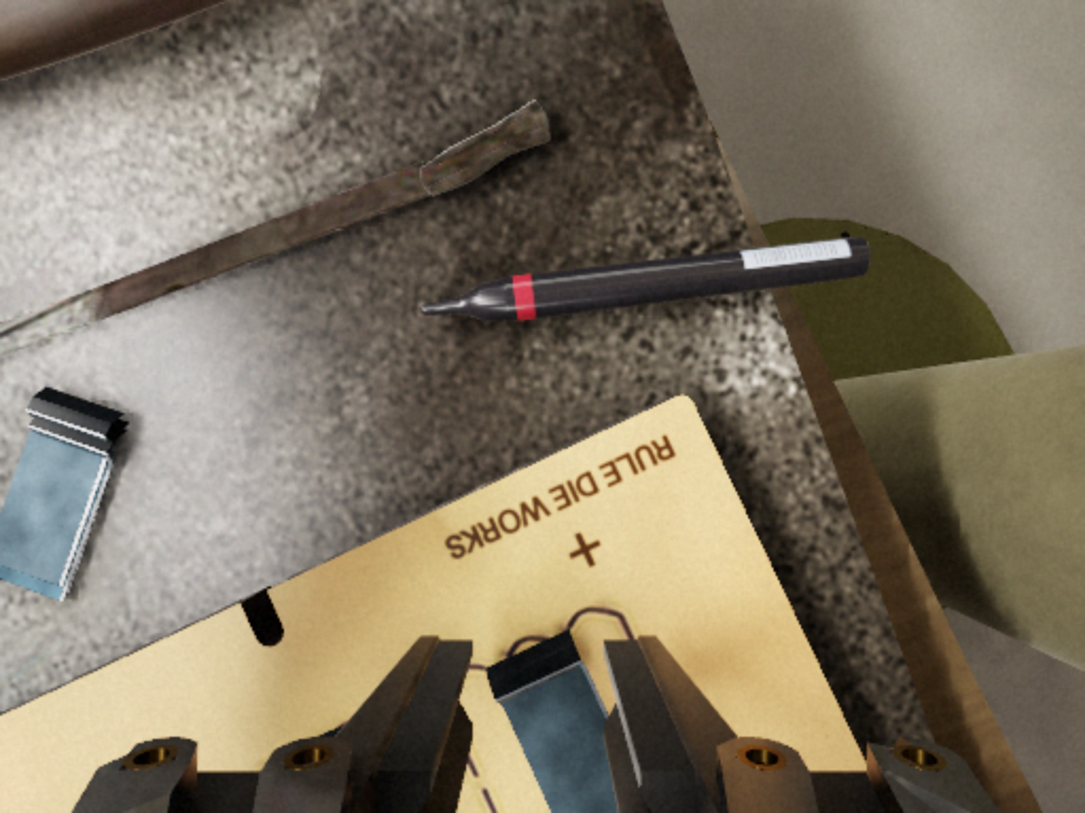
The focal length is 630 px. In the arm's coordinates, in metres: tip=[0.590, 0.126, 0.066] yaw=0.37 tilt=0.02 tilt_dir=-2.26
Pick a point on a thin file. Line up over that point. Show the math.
Thin file: pixel (526, 125)
Where the gripper would land: (540, 654)
Gap right in the image ≈ -0.005 m
Gap up in the image ≈ 0.140 m
Image right, in the arm's axes = (cos(yaw), sin(yaw)) = (cos(0.37), sin(0.37)) = (0.932, 0.362)
Image up, in the arm's axes = (-sin(yaw), cos(yaw)) = (-0.362, 0.932)
Move = gap right · image right + gap up · image up = -0.005 · (0.932, 0.362) + 0.140 · (-0.362, 0.932) = (-0.055, 0.129) m
New position = tip + move = (0.590, 0.126) + (-0.055, 0.129) = (0.535, 0.255) m
Distance to move = √((-0.055)² + 0.129²) = 0.140 m
Already lined up (within 0.02 m)? 0.140 ≥ 0.02, so no
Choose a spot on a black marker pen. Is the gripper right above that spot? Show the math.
Black marker pen: pixel (520, 301)
Where the gripper would land: (540, 654)
Gap right in the image ≈ -0.006 m
Gap up in the image ≈ 0.091 m
Image right, in the arm's axes = (cos(yaw), sin(yaw)) = (cos(0.37), sin(0.37)) = (0.932, 0.362)
Image up, in the arm's axes = (-sin(yaw), cos(yaw)) = (-0.362, 0.932)
Move = gap right · image right + gap up · image up = -0.006 · (0.932, 0.362) + 0.091 · (-0.362, 0.932) = (-0.039, 0.083) m
New position = tip + move = (0.590, 0.126) + (-0.039, 0.083) = (0.551, 0.209) m
Distance to move = √((-0.039)² + 0.083²) = 0.092 m
Lined up (within 0.02 m)? 0.092 ≥ 0.02, so no
